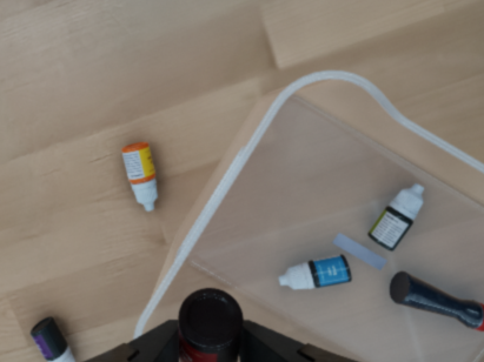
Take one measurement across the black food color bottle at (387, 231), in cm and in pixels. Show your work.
True size ≈ 2.5 cm
Endpoints: (379, 244), (401, 212)
Size in pixels = sqrt((401 - 379)^2 + (244 - 212)^2) = 39 px
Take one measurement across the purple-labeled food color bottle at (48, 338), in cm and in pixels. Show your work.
True size ≈ 2.9 cm
Endpoints: (39, 322), (59, 356)
Size in pixels = sqrt((59 - 39)^2 + (356 - 322)^2) = 39 px
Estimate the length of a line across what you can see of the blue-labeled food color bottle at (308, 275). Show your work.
True size ≈ 4.7 cm
Endpoints: (279, 281), (349, 267)
Size in pixels = sqrt((349 - 279)^2 + (281 - 267)^2) = 71 px
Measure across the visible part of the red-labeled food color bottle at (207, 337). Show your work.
True size ≈ 1.7 cm
Endpoints: (179, 337), (241, 337)
Size in pixels = 241 - 179 = 62 px
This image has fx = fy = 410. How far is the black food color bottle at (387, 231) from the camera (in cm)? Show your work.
Distance = focal length * true size / size in pixels = 410 * 2.5 / 39 = 26.3 cm
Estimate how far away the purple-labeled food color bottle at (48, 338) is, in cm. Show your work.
Distance = focal length * true size / size in pixels = 410 * 2.9 / 39 = 30.5 cm
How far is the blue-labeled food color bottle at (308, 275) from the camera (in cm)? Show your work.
Distance = focal length * true size / size in pixels = 410 * 4.7 / 71 = 27.1 cm
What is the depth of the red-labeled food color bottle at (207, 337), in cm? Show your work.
Distance = focal length * true size / size in pixels = 410 * 1.7 / 62 = 11.2 cm
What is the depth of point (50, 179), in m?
0.298
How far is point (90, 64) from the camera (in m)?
0.284
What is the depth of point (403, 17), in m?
0.267
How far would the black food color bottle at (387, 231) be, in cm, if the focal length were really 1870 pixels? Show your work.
Distance = focal length * true size / size in pixels = 1870 * 2.5 / 39 = 119.9 cm
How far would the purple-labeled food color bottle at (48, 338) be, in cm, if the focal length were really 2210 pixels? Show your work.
Distance = focal length * true size / size in pixels = 2210 * 2.9 / 39 = 164.3 cm
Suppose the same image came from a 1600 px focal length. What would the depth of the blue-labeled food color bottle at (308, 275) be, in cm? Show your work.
Distance = focal length * true size / size in pixels = 1600 * 4.7 / 71 = 105.9 cm
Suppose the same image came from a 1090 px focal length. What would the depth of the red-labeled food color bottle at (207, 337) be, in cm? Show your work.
Distance = focal length * true size / size in pixels = 1090 * 1.7 / 62 = 29.9 cm
